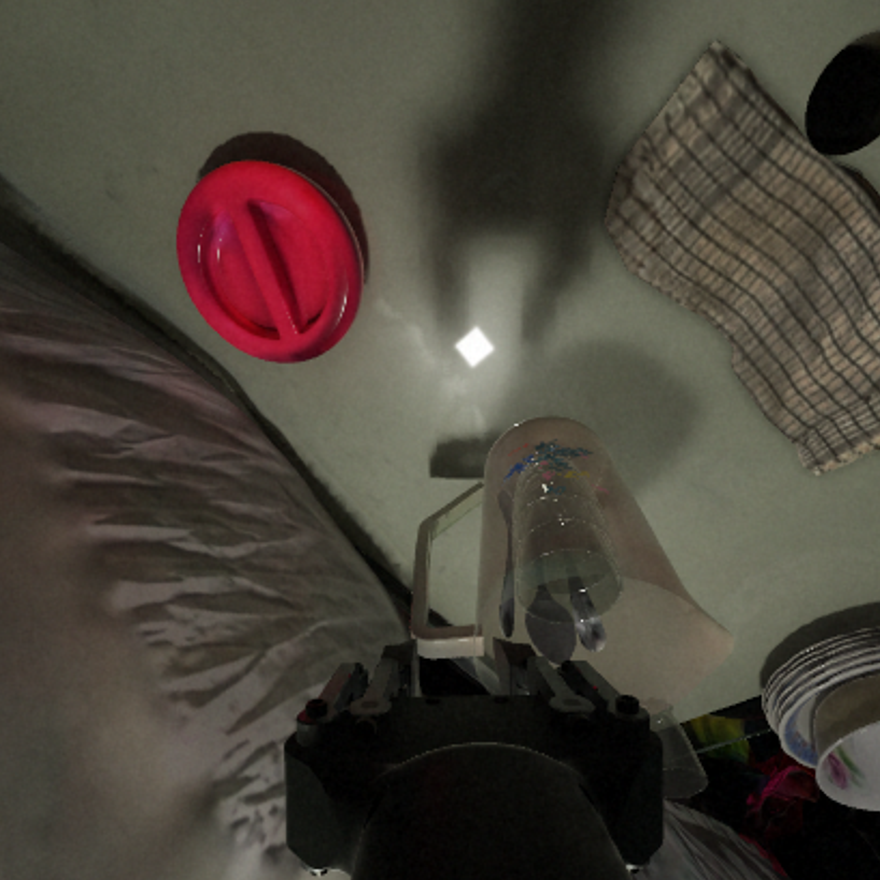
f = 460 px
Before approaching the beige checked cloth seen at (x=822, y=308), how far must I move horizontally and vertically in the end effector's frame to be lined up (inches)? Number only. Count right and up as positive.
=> 11.4, 8.6
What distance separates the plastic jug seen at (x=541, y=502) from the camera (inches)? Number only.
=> 11.8
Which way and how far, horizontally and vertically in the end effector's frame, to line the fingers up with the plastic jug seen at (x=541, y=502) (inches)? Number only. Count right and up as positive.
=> 2.4, 2.7
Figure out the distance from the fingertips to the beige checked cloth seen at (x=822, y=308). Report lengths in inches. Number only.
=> 15.2
